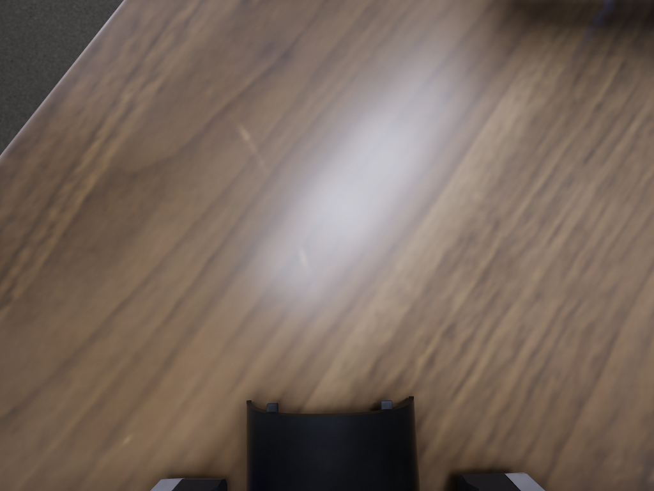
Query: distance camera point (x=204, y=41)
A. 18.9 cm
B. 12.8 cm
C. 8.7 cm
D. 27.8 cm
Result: C.
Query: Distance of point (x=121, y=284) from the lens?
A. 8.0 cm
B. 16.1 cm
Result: A.
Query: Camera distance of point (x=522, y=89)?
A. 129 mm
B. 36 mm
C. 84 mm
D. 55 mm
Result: C.
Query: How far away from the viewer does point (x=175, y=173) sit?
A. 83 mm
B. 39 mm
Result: A.
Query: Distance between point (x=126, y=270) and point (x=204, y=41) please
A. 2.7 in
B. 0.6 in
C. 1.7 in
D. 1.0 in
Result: A.
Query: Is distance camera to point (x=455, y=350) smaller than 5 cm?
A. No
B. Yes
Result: A.
